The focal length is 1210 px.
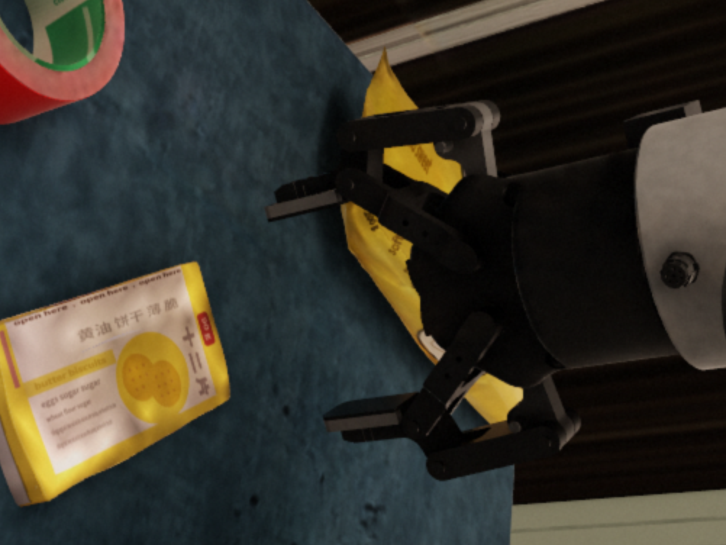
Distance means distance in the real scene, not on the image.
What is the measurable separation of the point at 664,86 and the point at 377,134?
0.67 meters

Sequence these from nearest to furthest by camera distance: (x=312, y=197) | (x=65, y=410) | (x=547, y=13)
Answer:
1. (x=312, y=197)
2. (x=65, y=410)
3. (x=547, y=13)

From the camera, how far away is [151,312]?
607mm

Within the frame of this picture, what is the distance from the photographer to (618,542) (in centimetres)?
149.3

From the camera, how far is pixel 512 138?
45.51 inches

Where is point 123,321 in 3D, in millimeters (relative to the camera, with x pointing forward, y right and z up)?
(588, -117, -24)

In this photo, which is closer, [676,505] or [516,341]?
[516,341]

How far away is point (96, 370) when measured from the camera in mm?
569

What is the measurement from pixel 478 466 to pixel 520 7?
65.4 cm

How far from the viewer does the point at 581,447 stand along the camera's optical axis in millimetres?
1448

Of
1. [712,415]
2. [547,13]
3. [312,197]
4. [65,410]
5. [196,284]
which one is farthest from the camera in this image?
[712,415]

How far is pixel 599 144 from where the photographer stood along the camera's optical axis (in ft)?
3.72

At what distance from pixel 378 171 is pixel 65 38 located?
188 mm

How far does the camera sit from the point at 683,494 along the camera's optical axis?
1451mm

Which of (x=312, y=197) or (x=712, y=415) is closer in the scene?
(x=312, y=197)

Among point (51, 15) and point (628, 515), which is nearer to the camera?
point (51, 15)

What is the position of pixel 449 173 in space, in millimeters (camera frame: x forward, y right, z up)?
(807, 58, 66)

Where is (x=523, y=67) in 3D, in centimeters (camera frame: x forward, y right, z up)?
(109.6, 14.6, 18.6)

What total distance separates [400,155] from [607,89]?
1.288ft

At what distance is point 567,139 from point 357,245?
43.2cm

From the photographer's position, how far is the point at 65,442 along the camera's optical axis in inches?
21.36

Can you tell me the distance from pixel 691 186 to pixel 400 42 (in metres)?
0.75

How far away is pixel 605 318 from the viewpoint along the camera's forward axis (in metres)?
0.41
